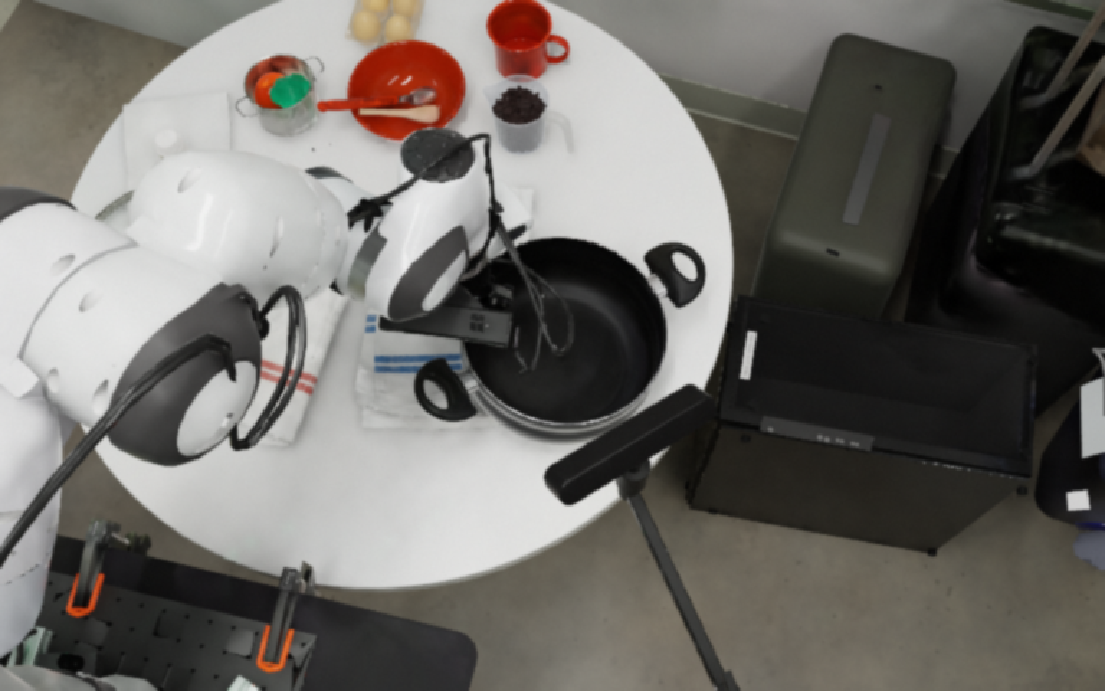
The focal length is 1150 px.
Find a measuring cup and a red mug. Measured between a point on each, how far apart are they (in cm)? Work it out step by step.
Measuring cup: at (521, 138), depth ≈ 153.3 cm
Red mug: at (521, 45), depth ≈ 164.9 cm
Offset in the image plane ≈ 15.6 cm
Depth offset = 164.9 − 153.3 = 11.6 cm
Straight-line distance = √(offset in the image plane² + depth offset²) = √(15.6² + 11.6²) = 19.4 cm
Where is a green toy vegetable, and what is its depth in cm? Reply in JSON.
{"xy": [284, 91], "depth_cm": 154.0}
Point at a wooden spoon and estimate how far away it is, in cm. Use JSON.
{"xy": [430, 113], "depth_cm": 159.4}
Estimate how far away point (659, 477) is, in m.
2.12
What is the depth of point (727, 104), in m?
2.38
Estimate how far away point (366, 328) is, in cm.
147.9
